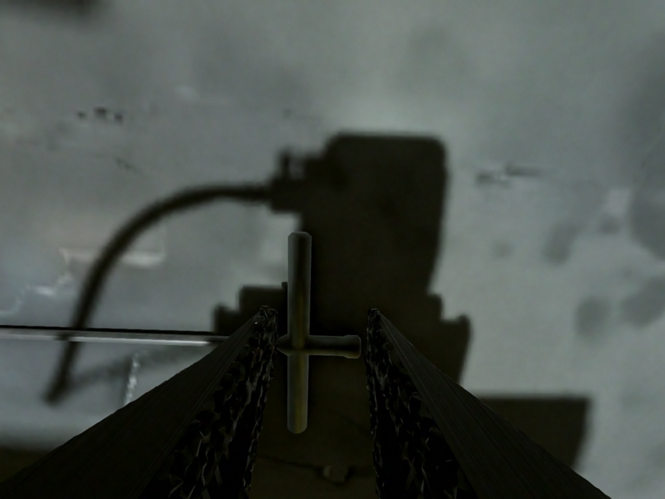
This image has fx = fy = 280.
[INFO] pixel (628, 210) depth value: 10.7 centimetres
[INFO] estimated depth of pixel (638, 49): 9.3 centimetres
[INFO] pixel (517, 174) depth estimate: 10.3 centimetres
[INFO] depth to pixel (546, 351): 12.3 centimetres
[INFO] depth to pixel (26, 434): 13.1 centimetres
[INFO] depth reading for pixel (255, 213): 10.6 centimetres
